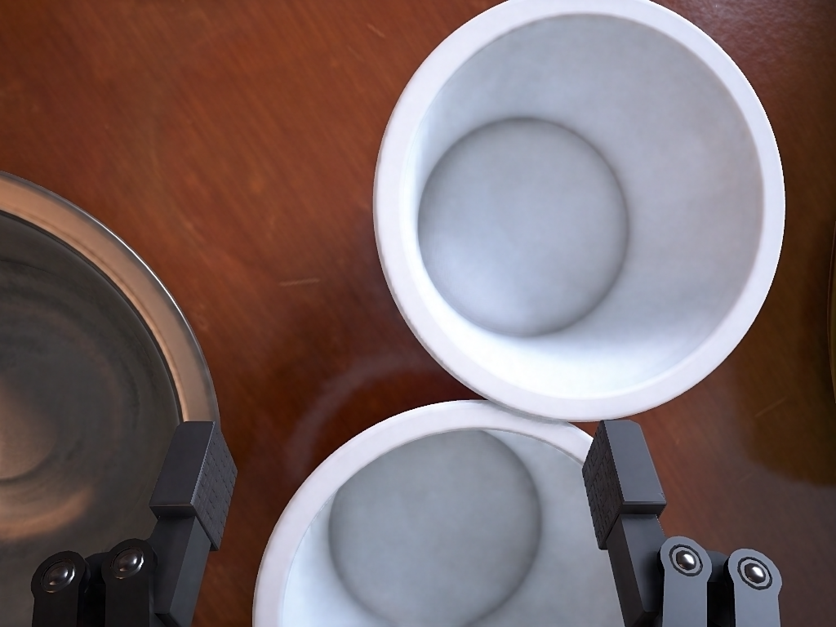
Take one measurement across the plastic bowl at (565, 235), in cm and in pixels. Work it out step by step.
Real size ~ 11.1 cm
Edges: (373, 211), (784, 211)
Size in pixels = 784 - 373 = 411 px
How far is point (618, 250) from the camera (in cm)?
21.4
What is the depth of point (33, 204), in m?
0.151
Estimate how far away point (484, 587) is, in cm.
21.6
